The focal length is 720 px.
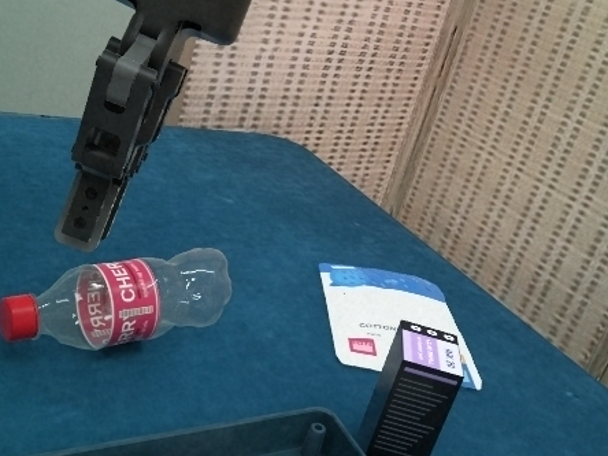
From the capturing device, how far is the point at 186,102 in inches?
39.65

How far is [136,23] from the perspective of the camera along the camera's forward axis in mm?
337

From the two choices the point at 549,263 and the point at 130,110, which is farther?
the point at 549,263

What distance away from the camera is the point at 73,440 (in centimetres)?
43.8

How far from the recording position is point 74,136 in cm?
86.1

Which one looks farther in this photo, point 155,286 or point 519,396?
point 519,396

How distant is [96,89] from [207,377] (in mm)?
266

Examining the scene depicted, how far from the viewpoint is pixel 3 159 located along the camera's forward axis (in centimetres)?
75.3

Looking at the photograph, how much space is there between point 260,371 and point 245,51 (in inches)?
22.86

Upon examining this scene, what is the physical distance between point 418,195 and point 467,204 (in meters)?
0.106

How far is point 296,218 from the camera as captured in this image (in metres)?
0.819

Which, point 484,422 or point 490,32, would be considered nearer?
point 484,422

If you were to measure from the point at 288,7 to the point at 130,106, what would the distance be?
720mm

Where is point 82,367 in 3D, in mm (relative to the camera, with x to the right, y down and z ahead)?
(-152, 96, 498)

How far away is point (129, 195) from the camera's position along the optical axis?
2.486ft

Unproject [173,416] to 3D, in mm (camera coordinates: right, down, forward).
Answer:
(-86, 125, 478)

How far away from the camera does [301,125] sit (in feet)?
3.590
